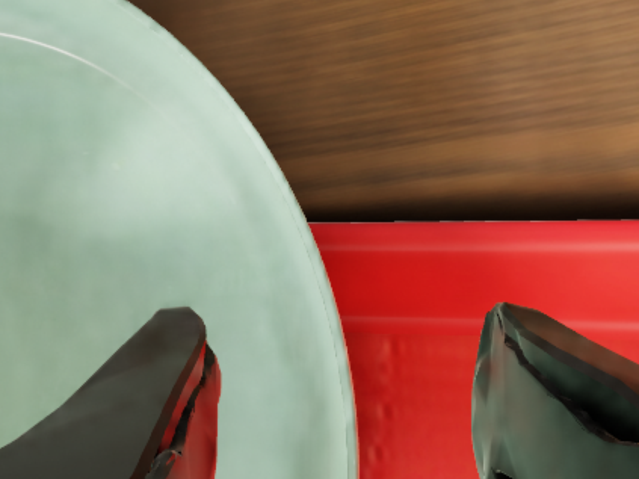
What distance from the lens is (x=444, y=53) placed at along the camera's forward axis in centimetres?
20.5

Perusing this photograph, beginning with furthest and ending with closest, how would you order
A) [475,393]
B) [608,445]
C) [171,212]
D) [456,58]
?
[456,58]
[171,212]
[475,393]
[608,445]

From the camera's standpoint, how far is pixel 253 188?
17.6cm

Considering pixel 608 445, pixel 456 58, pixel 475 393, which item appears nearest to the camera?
pixel 608 445

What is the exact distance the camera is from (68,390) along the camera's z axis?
0.185 meters

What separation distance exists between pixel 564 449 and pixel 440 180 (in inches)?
4.90

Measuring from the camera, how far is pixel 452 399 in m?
0.184

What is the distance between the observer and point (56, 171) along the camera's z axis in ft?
0.624

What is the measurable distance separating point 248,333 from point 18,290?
0.046m

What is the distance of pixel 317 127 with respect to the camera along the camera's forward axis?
20.8 centimetres

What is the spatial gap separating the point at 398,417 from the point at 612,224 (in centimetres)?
5.0

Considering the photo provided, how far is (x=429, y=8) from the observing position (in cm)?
20.8

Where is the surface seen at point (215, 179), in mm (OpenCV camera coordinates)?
(-18, -11, 182)

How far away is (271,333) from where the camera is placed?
17.6 centimetres

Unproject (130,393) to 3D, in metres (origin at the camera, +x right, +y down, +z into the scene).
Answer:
(-0.013, 0.011, 0.072)

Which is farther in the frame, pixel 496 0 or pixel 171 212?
pixel 496 0

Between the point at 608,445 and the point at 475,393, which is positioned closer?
the point at 608,445

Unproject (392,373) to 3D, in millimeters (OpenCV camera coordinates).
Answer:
(13, 24, 188)

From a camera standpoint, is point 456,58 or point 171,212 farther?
point 456,58

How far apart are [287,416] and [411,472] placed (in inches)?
0.99

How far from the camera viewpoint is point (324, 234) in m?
0.180

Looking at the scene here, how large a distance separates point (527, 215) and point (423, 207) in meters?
0.019

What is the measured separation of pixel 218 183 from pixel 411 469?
0.060m
